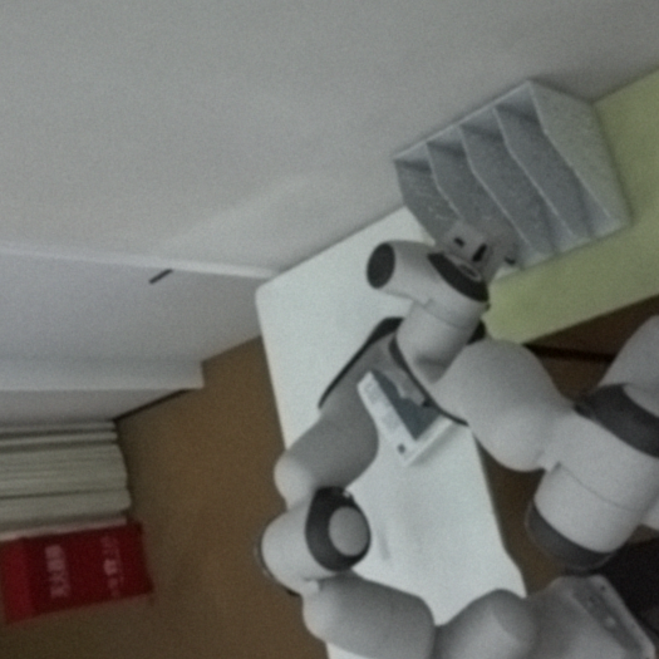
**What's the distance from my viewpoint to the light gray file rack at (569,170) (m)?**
Around 1.89m.

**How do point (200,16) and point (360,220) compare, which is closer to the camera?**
Point (200,16).

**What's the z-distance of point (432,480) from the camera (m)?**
Around 2.14m.

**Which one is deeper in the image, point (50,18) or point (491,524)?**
Point (491,524).

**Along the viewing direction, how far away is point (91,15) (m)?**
Around 1.26m.

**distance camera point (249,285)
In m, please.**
Around 2.92m.

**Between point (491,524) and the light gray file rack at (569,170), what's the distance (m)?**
Around 0.74m.

